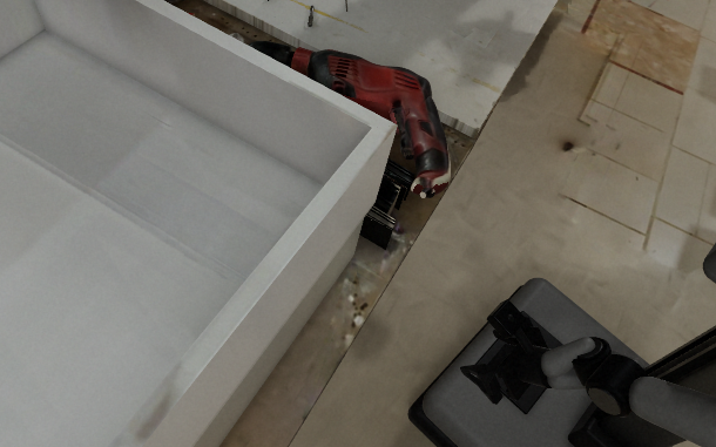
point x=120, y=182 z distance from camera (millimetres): 604
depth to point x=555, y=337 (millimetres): 1376
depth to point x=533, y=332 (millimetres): 906
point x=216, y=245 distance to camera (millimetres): 580
